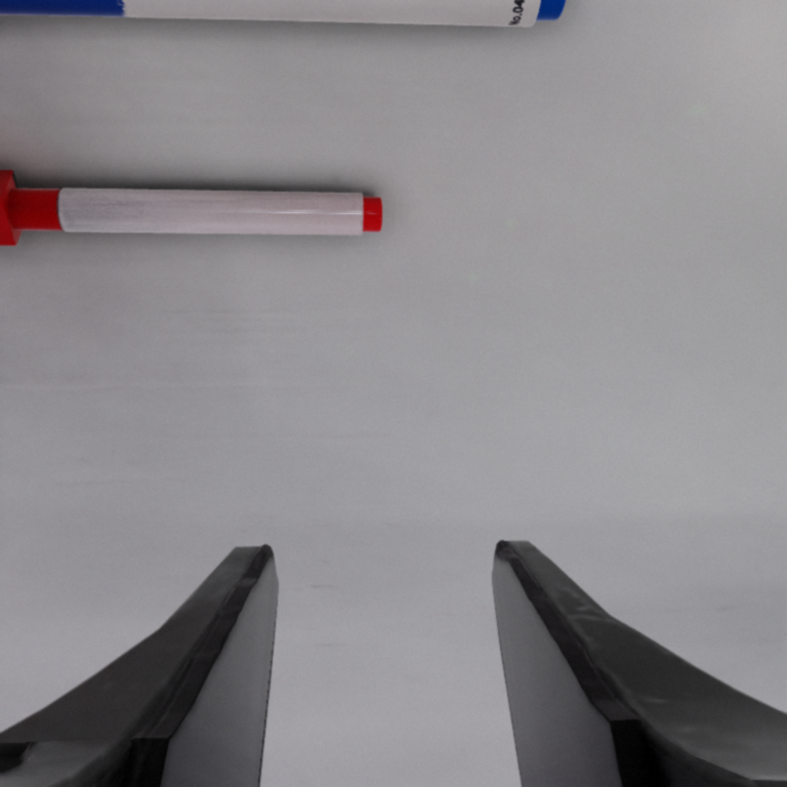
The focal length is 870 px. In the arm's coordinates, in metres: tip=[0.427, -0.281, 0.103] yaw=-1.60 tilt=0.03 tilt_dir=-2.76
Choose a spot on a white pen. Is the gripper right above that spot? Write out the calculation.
White pen: pixel (72, 210)
Where the gripper would land: (368, 227)
Offset right in the image: about -0.064 m
Offset up in the image: about 0.008 m
Image right, in the arm's axes = (cos(yaw), sin(yaw)) = (cos(-1.60), sin(-1.60)) = (-0.029, -1.000)
Image up, in the arm's axes = (-sin(yaw), cos(yaw)) = (1.000, -0.029)
Move = offset right * image right + offset up * image up = -0.064 * (-0.029, -1.000) + 0.008 * (1.000, -0.029) = (0.010, 0.064) m
New position = tip + move = (0.427, -0.281) + (0.010, 0.064) = (0.437, -0.217) m
Distance to move = sqrt(0.010^2 + 0.064^2) = 0.065 m
Lined up (within 0.02 m)? 0.065 >= 0.02, so no
